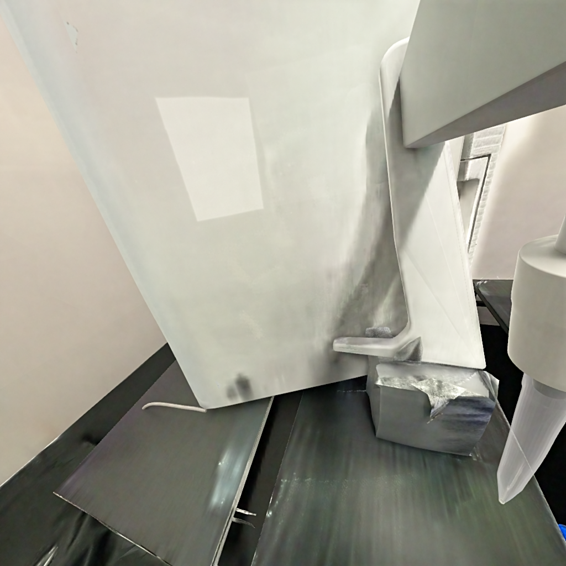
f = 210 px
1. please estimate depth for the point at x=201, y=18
14.1 cm.
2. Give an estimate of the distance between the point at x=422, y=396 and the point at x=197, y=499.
28.6 cm.
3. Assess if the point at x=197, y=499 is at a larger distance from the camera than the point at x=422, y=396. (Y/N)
Y.
